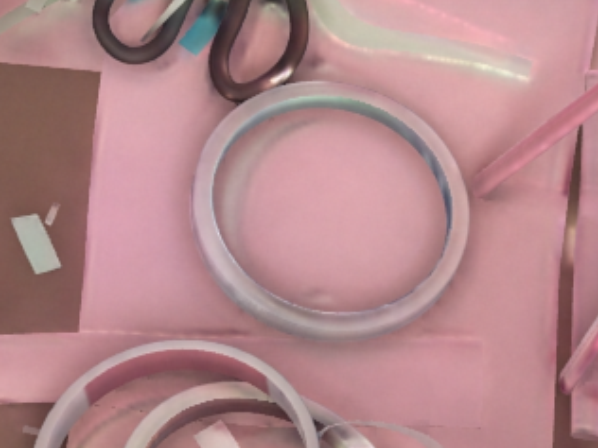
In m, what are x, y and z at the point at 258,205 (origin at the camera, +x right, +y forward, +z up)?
(-0.013, 1.196, 0.006)

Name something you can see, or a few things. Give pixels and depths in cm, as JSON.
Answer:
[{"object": "pale tape roll", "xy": [207, 231], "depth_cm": 117.7}]

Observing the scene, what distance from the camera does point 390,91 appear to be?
122.0 cm

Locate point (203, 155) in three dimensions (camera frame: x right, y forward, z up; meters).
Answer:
(-0.030, 1.189, 0.022)

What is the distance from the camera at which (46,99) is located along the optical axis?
47.39 inches

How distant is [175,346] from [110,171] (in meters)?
0.073

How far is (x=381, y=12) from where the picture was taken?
1232 millimetres

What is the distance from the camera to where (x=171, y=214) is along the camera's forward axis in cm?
119.0

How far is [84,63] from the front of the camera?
121.0 centimetres

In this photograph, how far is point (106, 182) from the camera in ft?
3.910

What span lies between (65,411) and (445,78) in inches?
7.01

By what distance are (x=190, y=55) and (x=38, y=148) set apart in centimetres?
6.0

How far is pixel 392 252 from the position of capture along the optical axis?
47.05 inches

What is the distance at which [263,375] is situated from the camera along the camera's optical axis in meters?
1.142

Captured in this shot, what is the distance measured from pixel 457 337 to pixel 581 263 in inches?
1.90
